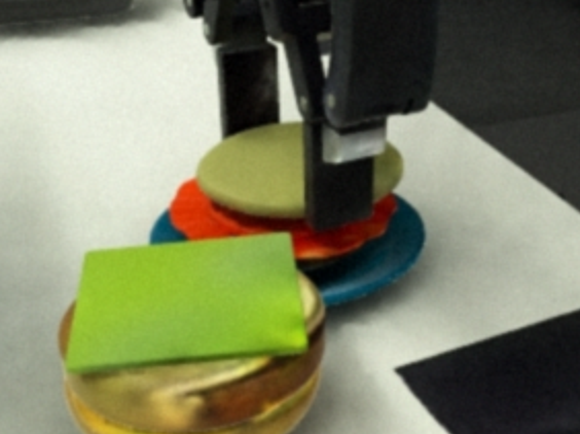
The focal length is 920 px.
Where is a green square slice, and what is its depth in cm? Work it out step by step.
Position in the image: (118, 309)
Edges: (74, 312), (300, 292)
Apparent size = √((300 - 74)² + (312 - 292)²) = 227 px
Real size ≈ 5.7 cm
Depth = focal length · real size / apparent size = 920 · 5.7 / 227 = 23.1 cm
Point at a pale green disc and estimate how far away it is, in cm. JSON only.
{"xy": [243, 161], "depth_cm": 32.1}
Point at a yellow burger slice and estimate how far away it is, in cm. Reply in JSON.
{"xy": [89, 416], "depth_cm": 22.2}
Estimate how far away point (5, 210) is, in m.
0.363
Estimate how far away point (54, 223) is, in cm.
35.5
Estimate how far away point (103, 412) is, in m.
0.218
